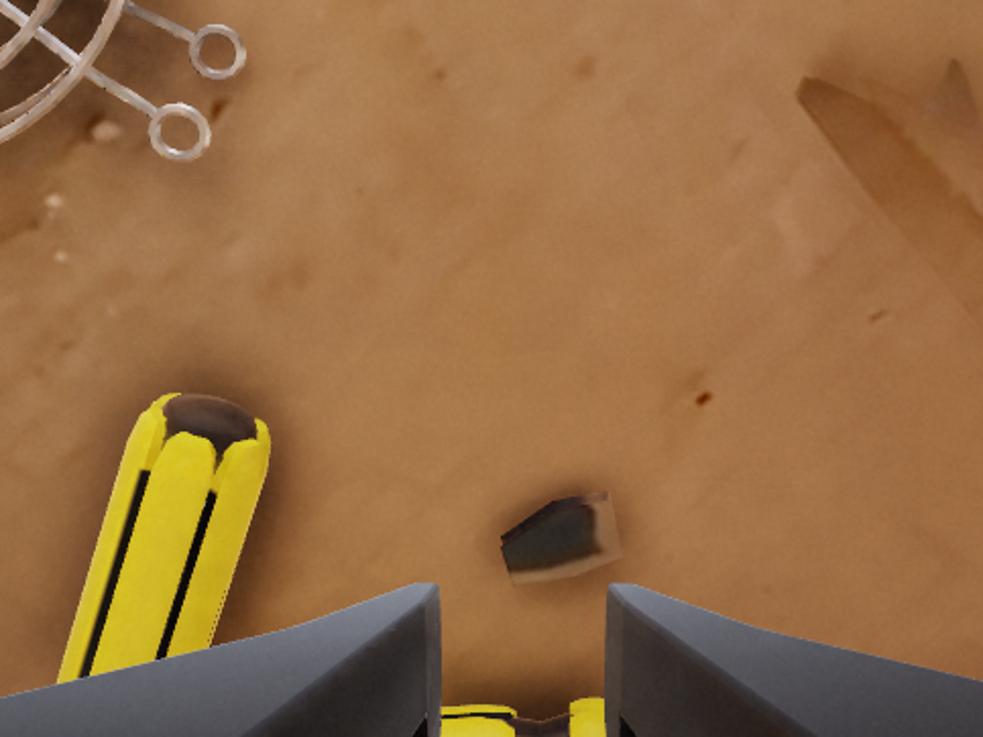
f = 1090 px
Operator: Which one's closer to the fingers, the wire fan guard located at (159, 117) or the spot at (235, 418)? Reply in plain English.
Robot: Closest is the spot at (235, 418).
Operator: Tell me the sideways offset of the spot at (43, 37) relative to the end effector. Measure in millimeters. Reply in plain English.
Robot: 65 mm left to line up with the spot at (43, 37).
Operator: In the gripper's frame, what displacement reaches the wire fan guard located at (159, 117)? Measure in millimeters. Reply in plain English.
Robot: The TCP reaches the wire fan guard located at (159, 117) after a tool-frame translation of 51 mm left, 49 mm up and 59 mm forward.
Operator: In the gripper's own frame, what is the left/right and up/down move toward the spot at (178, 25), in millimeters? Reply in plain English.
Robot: 49 mm left and 61 mm up in the tool frame.
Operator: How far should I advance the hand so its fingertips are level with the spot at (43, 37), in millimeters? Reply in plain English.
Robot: Around 57 mm forward.
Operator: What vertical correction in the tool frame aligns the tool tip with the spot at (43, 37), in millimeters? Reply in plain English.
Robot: Looks like 59 mm up.
